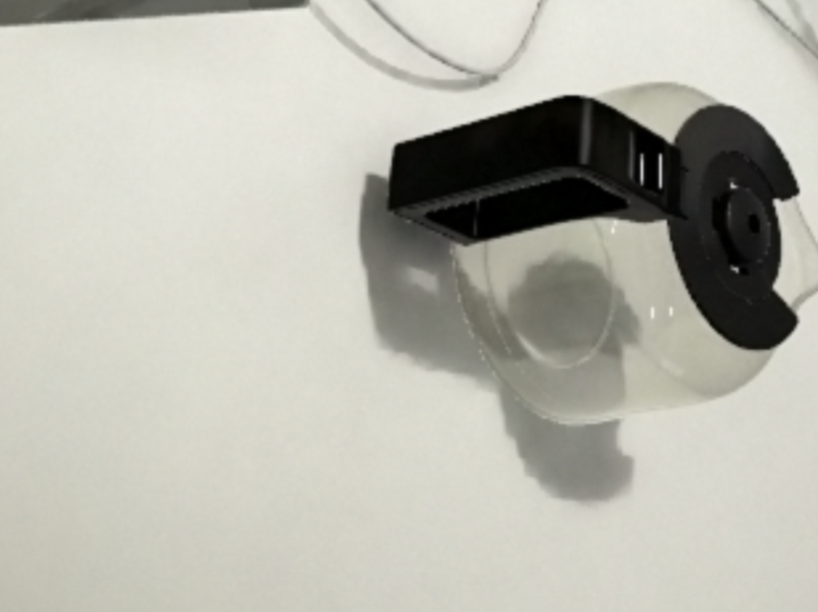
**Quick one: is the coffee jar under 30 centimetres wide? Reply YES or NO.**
YES

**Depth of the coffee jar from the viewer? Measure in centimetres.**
60.4 centimetres

